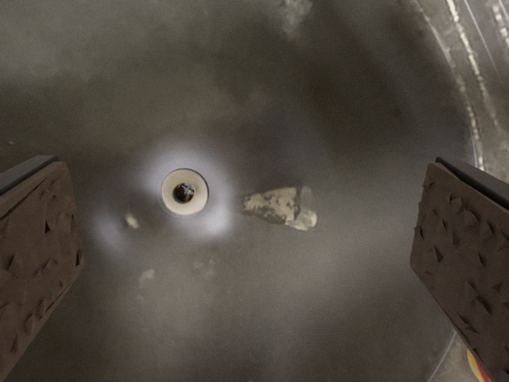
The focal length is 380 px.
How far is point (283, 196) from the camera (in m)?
0.44
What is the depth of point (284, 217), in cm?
44.1
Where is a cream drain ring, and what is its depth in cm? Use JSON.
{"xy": [182, 195], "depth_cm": 48.4}
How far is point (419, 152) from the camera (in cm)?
31.3
